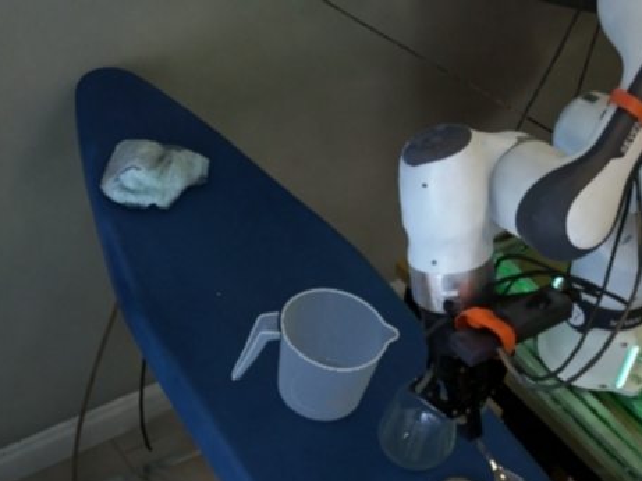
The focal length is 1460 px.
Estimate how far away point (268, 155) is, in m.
2.60
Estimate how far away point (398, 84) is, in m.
2.68
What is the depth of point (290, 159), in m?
2.65
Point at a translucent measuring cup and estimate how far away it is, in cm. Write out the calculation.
Position in the image: (330, 353)
Edge pixels: (290, 407), (356, 296)
Span in pixels = √((356 − 290)² + (407 − 296)²) = 129 px
True span ≈ 15.9 cm
Distance = focal length × true span ÷ span in pixels = 1460 × 15.9 ÷ 129 = 180.0 cm
